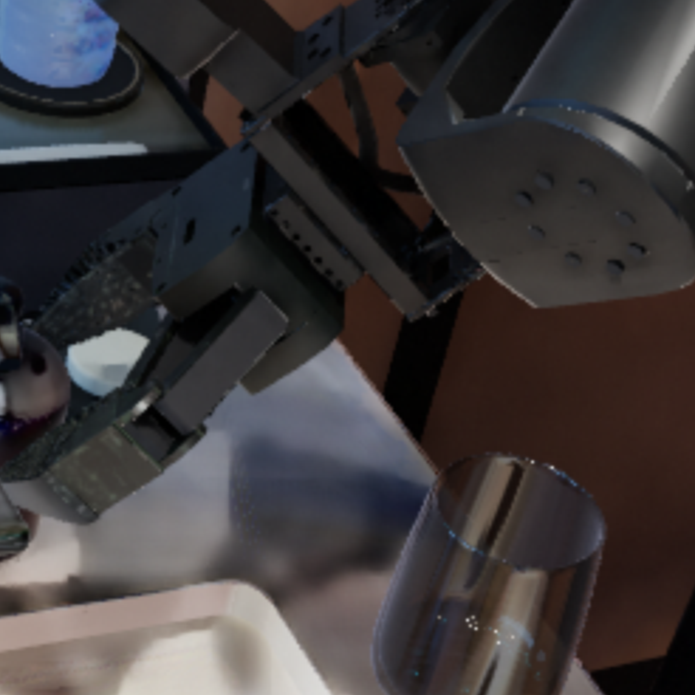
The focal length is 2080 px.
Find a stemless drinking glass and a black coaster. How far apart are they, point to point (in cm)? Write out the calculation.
Stemless drinking glass: pixel (461, 614), depth ~ 77.8 cm
Black coaster: pixel (128, 88), depth ~ 98.9 cm
Difference in the image plane ~ 28.4 cm
Depth difference = 98.9 - 77.8 = 21.1 cm
Distance = sqrt(difference in the image plane**2 + depth difference**2) = sqrt(28.4**2 + 21.1**2) = 35.4 cm
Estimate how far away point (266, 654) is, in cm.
88.2
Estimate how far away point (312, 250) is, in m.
0.741
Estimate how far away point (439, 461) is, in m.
1.576
